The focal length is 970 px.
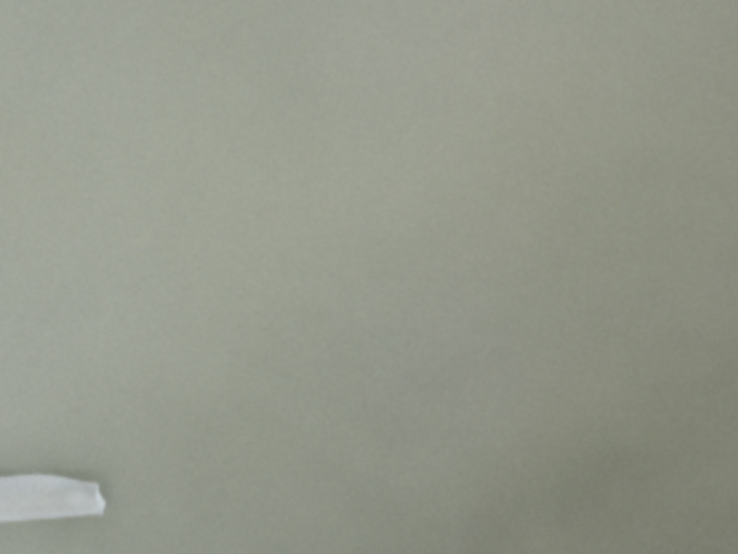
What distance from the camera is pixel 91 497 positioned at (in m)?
0.196

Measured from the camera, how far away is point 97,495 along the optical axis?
0.197 meters

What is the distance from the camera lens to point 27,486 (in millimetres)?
197

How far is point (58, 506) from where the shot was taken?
197 millimetres
